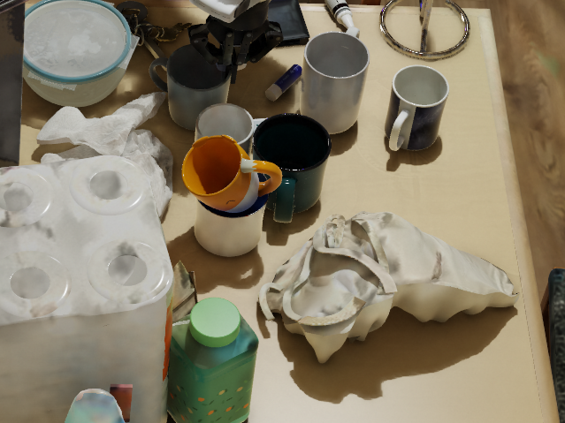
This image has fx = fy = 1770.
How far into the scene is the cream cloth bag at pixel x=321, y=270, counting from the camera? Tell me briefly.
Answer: Roughly 2.21 metres from the viewpoint.
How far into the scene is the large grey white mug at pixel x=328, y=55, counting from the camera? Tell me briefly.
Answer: Roughly 2.44 metres from the viewpoint.
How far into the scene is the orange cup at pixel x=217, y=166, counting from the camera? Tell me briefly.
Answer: Roughly 2.28 metres from the viewpoint.
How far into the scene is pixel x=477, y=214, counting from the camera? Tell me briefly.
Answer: Roughly 2.39 metres from the viewpoint.
